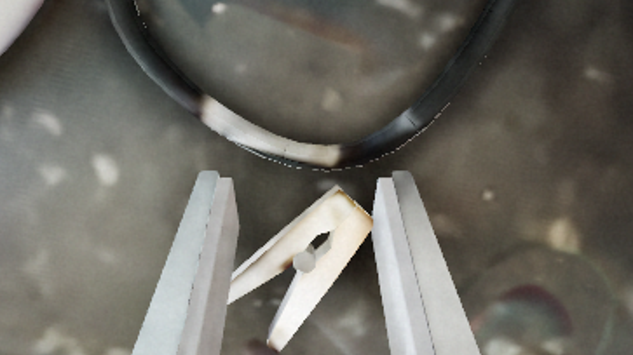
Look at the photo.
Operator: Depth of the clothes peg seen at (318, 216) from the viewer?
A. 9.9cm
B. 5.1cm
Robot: A. 9.9cm
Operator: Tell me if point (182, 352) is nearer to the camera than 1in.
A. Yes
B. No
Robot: B. No
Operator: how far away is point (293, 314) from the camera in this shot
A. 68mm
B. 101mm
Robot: B. 101mm
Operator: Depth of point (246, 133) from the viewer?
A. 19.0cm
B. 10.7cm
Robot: B. 10.7cm
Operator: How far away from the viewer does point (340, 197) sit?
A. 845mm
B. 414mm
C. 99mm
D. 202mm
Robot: C. 99mm
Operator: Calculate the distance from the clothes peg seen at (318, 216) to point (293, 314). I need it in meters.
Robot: 0.024m
